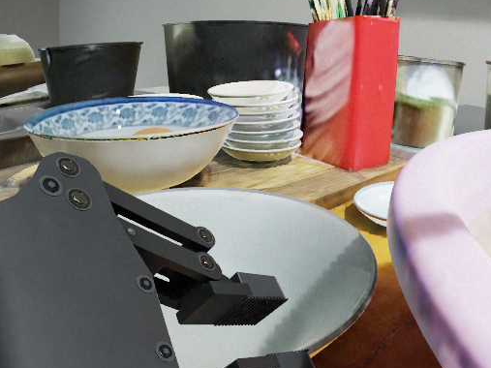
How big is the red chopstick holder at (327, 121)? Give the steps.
True size ~ 16.5 cm
Edge pixels: (342, 168), (355, 16)
Apparent size = sqrt((355 - 342)**2 + (168 - 16)**2) = 153 px
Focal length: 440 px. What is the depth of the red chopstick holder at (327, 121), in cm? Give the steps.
Distance = focal length * true size / apparent size = 440 * 16.5 / 153 = 47.5 cm
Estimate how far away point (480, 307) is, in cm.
6.3
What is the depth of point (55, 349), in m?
0.066
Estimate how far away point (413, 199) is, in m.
0.111
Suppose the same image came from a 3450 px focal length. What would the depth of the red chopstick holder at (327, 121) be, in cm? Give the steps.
Distance = focal length * true size / apparent size = 3450 * 16.5 / 153 = 372.1 cm
